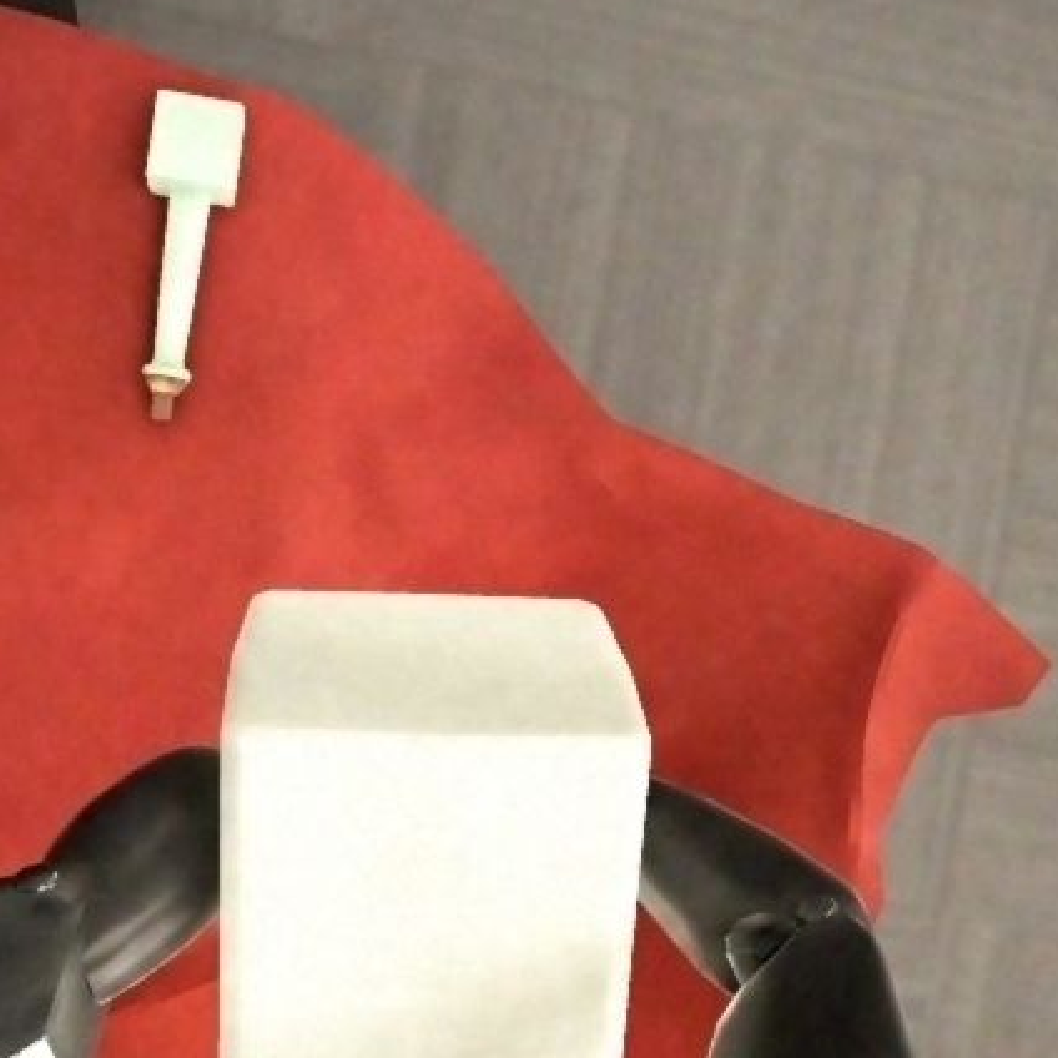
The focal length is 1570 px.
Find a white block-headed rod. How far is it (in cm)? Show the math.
Pixel: (440, 949)
Endpoints: (220, 990), (628, 990)
Span in the image = 628 - 220 = 408 px
Actual span ~ 4.1 cm
Depth = focal length * actual span / span in the image = 1570 * 4.1 / 408 = 15.8 cm
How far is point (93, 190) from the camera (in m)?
0.780
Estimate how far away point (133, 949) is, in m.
0.163
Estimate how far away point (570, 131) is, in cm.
105.5
